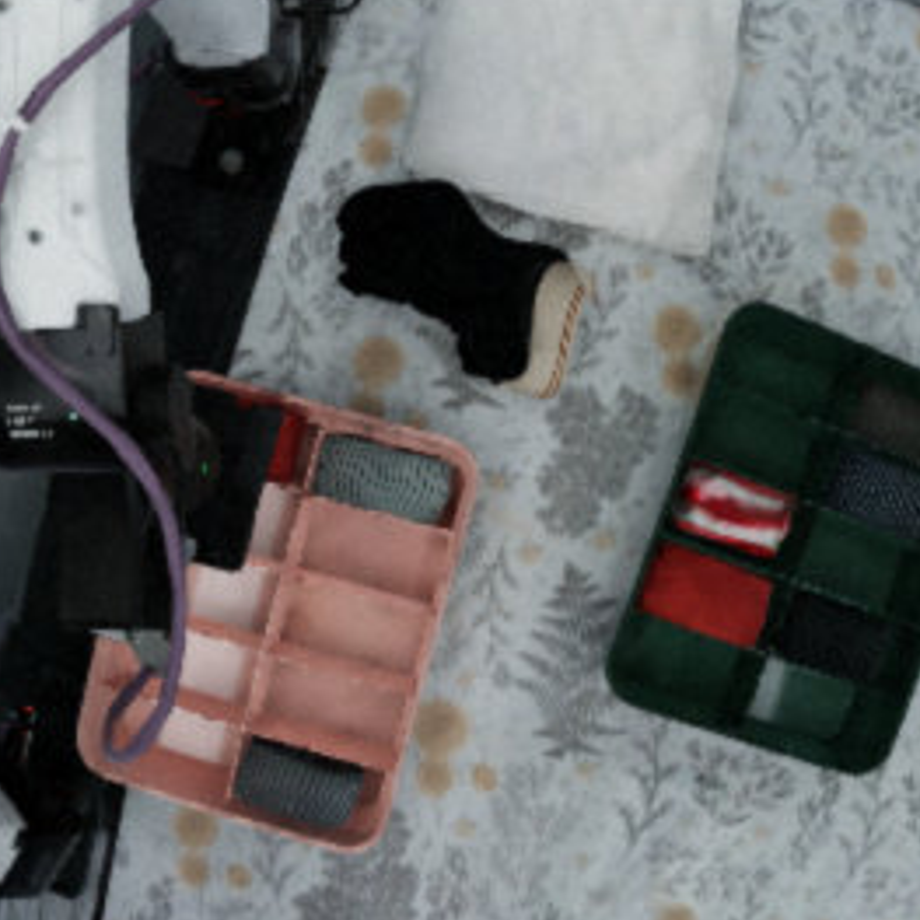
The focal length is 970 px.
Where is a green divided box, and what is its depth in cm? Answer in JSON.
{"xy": [736, 414], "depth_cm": 76.4}
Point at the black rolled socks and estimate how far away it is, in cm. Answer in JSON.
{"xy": [851, 645], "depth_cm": 69.7}
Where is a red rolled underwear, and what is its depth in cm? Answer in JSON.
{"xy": [694, 596], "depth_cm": 68.5}
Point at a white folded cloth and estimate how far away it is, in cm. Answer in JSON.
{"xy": [603, 47], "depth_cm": 75.8}
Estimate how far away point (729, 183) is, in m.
0.78
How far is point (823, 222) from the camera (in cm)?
78.1
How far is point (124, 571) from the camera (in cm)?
40.1
